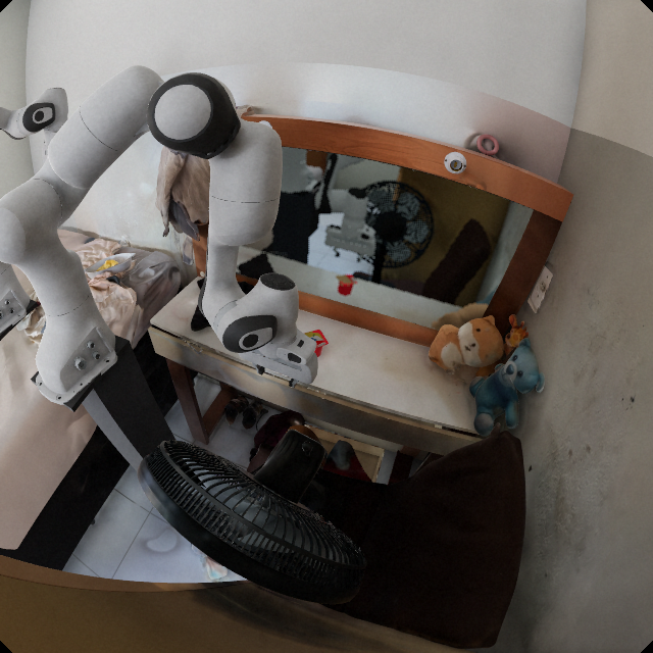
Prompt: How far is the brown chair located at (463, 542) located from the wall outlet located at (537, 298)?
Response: ~61.1 centimetres

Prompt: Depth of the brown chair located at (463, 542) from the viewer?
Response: ~43.6 centimetres

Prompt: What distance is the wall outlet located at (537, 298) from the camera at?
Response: ~68.9 centimetres

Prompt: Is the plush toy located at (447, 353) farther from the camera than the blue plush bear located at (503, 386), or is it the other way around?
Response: The plush toy

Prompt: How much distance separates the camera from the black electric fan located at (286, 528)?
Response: ~32.7 centimetres

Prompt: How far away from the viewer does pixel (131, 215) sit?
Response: ~120.2 centimetres

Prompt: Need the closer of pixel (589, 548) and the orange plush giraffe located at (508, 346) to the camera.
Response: Pixel (589, 548)

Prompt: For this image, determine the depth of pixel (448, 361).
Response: ~85.2 centimetres

